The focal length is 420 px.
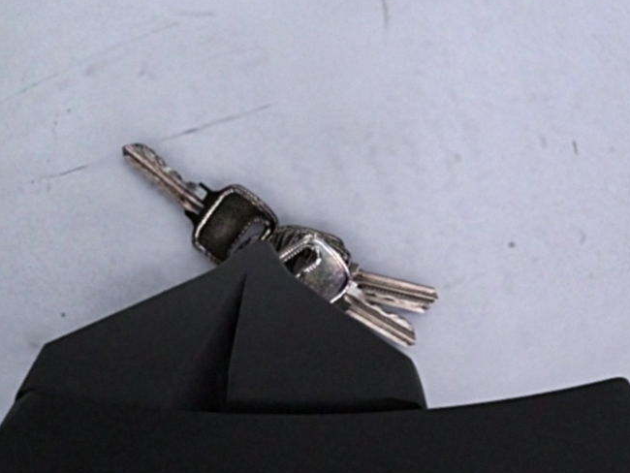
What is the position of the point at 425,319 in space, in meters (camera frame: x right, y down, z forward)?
(0.036, 0.027, 0.132)

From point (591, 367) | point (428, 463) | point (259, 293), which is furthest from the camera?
point (591, 367)

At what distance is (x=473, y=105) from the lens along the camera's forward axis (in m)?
0.125

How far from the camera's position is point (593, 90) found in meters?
0.128

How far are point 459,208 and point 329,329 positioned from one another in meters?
0.092

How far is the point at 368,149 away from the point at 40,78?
113mm

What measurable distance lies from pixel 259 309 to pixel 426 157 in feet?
0.289

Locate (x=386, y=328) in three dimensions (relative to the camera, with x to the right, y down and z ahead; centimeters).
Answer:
(2.2, 2.9, 12.8)

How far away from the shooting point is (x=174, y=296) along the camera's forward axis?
0.202 feet

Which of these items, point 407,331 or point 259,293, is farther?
point 407,331

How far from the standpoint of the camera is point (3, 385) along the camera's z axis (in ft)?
0.411

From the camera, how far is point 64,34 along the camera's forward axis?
113mm

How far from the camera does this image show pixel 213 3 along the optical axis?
0.116 metres

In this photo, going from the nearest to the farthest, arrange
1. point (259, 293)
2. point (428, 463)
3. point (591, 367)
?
point (428, 463) → point (259, 293) → point (591, 367)

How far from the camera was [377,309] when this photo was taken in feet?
0.413

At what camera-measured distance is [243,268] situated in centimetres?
8.0

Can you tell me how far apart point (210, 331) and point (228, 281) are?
0.021 m

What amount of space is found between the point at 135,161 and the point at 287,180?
0.047m

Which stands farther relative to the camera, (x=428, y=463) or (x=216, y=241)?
(x=216, y=241)

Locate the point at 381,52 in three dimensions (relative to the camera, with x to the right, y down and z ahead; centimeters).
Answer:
(2.1, -5.7, 12.2)

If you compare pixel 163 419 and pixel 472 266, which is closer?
pixel 163 419

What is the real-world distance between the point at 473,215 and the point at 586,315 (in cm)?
6.6

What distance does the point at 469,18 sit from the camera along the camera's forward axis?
0.400ft
